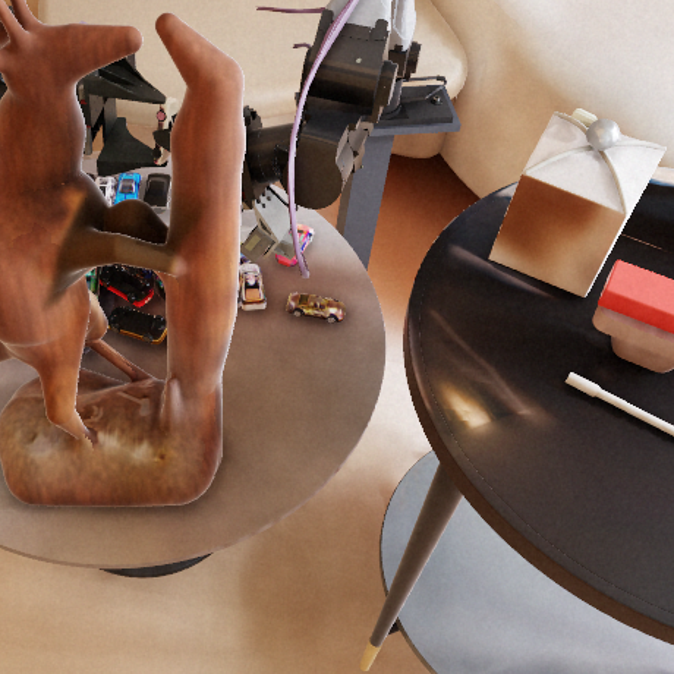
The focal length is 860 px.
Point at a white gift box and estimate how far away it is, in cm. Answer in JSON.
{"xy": [598, 172], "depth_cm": 71.7}
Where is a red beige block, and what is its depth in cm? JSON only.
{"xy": [645, 328], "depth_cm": 69.6}
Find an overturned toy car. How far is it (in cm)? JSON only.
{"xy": [154, 333], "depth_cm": 97.0}
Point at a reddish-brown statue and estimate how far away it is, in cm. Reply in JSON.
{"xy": [79, 410], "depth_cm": 83.7}
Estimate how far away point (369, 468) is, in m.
1.327
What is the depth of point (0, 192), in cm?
65.0
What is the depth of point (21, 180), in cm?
63.6
